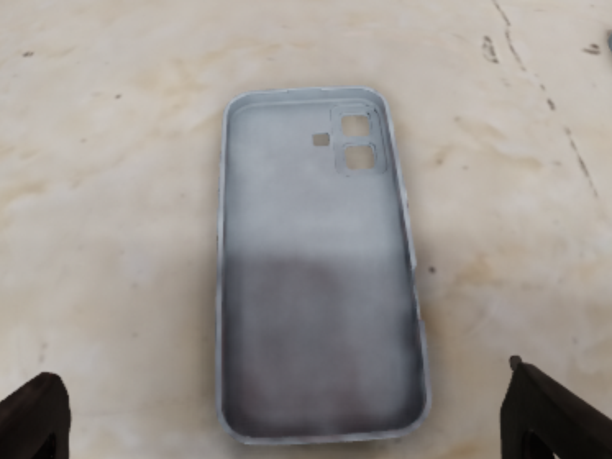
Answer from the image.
Which is the more faraway one, the spot at pixel (535, 138) or the spot at pixel (552, 361)? Answer in a sentence.
When the spot at pixel (535, 138) and the spot at pixel (552, 361) are compared by camera distance, the farther is the spot at pixel (535, 138).
From where the camera stands, is the blue phone case at (289, 233) or the spot at pixel (479, 49) closer? Answer in a sentence.
Looking at the blue phone case at (289, 233) and the spot at pixel (479, 49), the camera sits closer to the blue phone case at (289, 233).
Distance from the blue phone case at (289, 233) to the spot at pixel (583, 340)? Answer in a sentence.
From the spot at pixel (583, 340) to the blue phone case at (289, 233) it is 13.1 cm.
